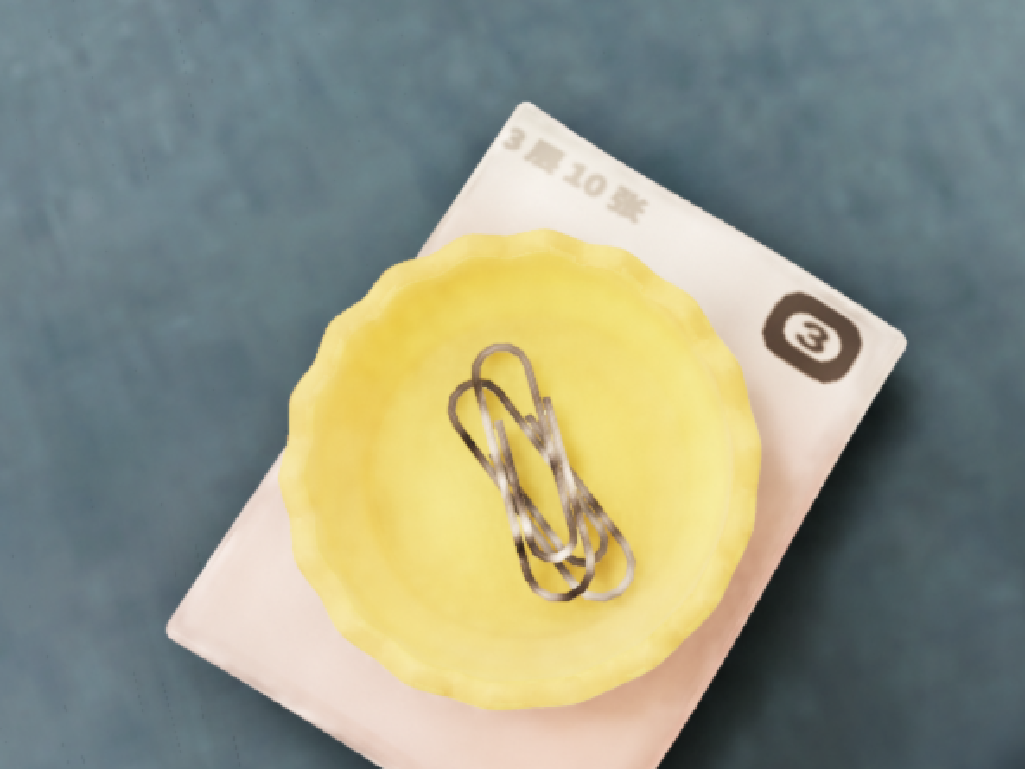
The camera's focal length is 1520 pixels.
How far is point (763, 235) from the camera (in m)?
0.198
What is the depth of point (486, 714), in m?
0.164
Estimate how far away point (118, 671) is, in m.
0.191
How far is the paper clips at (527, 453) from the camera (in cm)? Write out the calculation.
Physical span ≈ 2.9 cm
Endpoints: (498, 344), (568, 600)
Span in pixels = √((568 - 498)² + (600 - 344)²) = 265 px
Depth = focal length × physical span / span in pixels = 1520 × 2.9 / 265 = 16.6 cm
